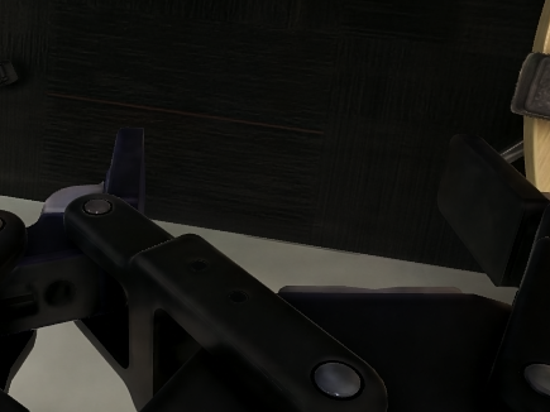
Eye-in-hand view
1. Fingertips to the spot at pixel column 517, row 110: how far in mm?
438
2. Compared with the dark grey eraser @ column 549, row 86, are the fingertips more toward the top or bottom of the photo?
bottom
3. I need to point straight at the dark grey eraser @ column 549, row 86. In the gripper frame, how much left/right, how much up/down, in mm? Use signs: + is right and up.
270, -98
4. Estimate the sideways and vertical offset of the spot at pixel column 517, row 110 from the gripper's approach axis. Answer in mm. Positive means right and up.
260, -126
